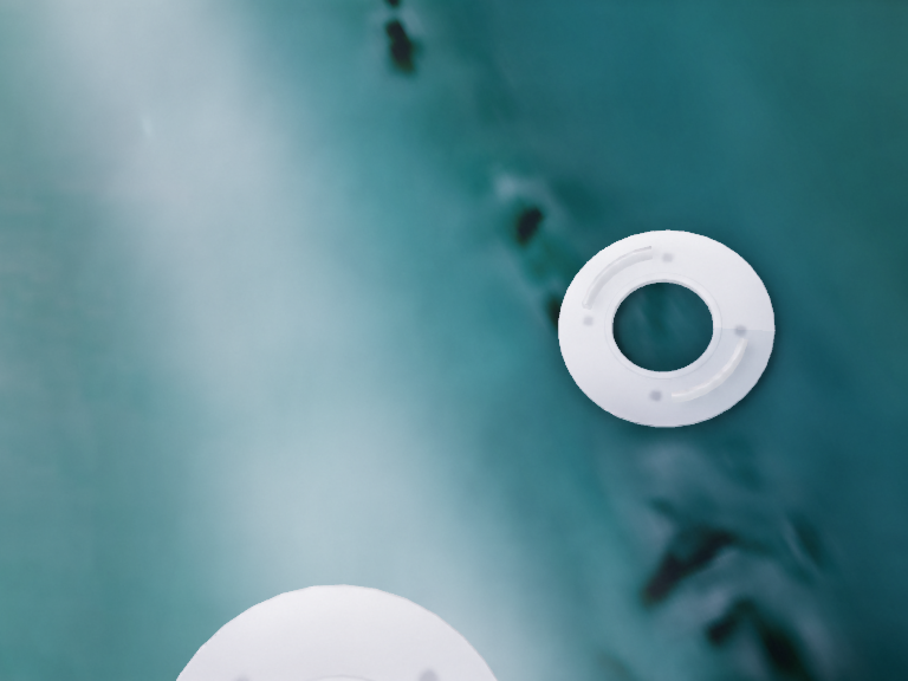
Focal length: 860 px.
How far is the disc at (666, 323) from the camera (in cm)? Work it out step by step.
Physical span ≈ 4.6 cm
Opposite edges: (666, 230), (666, 426)
Span in pixels = 426 - 230 = 196 px
Depth = focal length × physical span / span in pixels = 860 × 4.6 / 196 = 20.2 cm
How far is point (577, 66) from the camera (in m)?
0.22
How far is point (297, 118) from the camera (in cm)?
24.7
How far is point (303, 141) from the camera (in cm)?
24.5
